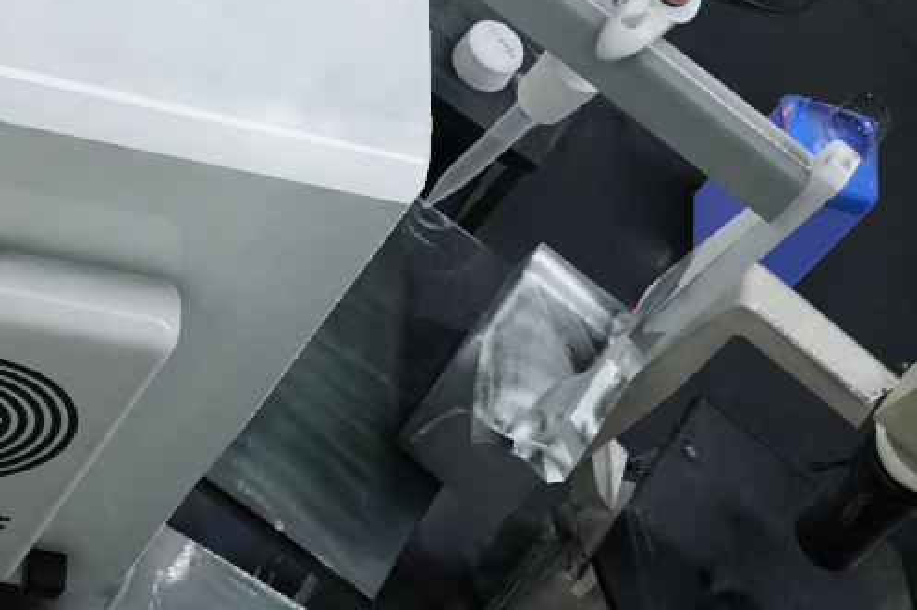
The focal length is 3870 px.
Tell me if the white bottle cap at x=490, y=63 would slide into a 0.02 metres opening without touching the sides.
Answer:
nope
